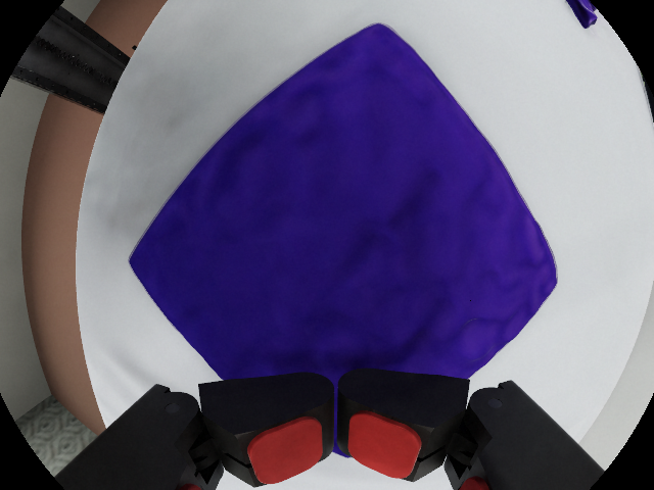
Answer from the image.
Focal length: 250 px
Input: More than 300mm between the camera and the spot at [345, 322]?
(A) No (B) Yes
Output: A
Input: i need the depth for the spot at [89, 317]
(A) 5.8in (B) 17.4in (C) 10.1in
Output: A
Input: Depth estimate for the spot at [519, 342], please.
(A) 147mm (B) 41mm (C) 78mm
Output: A
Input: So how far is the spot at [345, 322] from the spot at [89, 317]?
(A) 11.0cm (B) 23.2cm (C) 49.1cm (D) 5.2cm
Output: B
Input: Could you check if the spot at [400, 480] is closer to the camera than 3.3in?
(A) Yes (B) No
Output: B
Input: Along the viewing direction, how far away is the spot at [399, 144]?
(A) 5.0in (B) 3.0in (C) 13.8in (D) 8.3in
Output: A
